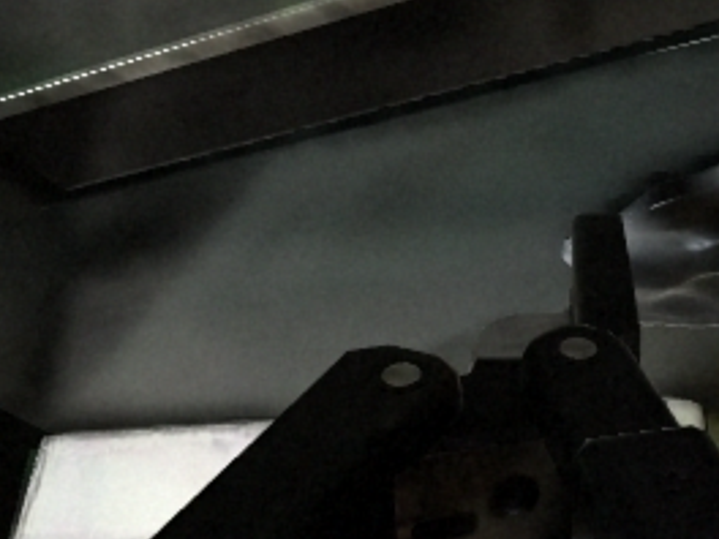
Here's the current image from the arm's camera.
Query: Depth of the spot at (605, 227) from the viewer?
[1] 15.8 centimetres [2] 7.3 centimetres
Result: [1]
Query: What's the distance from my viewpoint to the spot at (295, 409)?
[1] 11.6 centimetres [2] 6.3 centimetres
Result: [1]
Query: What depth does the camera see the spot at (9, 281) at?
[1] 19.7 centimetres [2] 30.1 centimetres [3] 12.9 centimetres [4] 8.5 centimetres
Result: [2]
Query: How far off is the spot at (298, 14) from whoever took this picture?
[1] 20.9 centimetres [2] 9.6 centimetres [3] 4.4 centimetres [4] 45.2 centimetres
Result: [1]
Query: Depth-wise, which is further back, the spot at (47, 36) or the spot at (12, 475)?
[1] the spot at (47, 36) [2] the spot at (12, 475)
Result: [2]
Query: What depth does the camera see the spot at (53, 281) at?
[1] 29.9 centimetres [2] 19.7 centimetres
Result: [1]
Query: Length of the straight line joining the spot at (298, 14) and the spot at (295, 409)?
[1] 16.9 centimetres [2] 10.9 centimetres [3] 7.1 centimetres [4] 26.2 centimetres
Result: [2]
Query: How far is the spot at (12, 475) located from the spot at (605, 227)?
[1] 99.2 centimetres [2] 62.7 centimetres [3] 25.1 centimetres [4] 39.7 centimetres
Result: [4]
